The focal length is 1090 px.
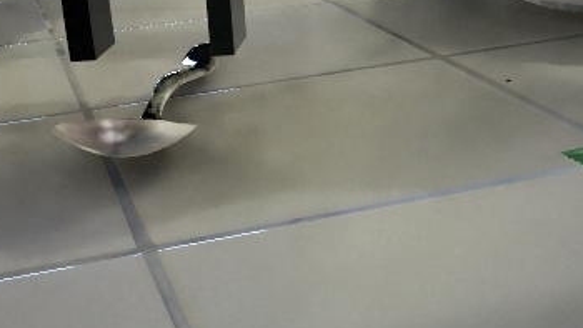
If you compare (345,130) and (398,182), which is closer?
(398,182)

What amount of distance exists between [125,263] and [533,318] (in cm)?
7.9

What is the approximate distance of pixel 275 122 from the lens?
0.948 ft

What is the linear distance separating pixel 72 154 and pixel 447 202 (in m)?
0.103

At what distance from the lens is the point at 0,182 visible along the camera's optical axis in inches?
10.25

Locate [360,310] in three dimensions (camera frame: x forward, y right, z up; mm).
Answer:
(182, 12, -25)

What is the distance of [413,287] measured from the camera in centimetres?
18.8

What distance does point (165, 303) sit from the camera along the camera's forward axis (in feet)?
0.628

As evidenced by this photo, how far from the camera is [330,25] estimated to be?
0.400m

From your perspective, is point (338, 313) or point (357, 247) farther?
point (357, 247)

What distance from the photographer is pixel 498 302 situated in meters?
0.180

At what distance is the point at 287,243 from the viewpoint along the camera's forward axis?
211 mm

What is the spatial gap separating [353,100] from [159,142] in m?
0.070

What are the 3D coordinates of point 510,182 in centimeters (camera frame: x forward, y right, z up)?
(23.4, 4.7, -0.4)

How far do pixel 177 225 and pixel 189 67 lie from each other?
0.115 m

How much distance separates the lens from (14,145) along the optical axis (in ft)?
0.945
